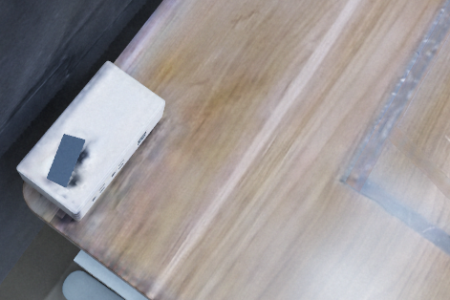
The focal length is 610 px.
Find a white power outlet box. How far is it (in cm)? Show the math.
Position in the image: (101, 148)
Edge pixels: (45, 197), (137, 81)
Apparent span = sqrt((137 - 45)^2 + (197 - 81)^2) = 148 px
Physical span: about 14.0 cm
Depth = focal length * physical span / apparent span = 610 * 14.0 / 148 = 57.7 cm
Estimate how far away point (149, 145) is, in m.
0.619
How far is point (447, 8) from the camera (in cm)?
69.4
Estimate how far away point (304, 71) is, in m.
0.657
